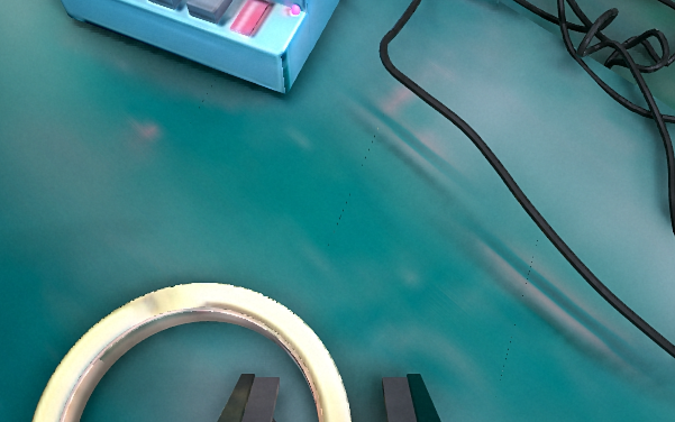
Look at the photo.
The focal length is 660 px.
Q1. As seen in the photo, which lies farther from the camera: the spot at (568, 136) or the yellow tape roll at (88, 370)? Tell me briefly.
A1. The spot at (568, 136), by depth.

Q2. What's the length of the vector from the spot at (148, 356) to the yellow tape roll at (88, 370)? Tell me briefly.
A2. About 0.02 metres, straight-line.

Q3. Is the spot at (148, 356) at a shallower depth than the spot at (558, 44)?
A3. yes

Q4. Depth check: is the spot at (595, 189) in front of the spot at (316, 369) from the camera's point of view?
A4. no

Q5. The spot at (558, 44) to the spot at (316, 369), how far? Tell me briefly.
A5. roughly 0.17 metres

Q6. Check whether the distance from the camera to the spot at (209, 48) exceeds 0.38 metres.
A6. no

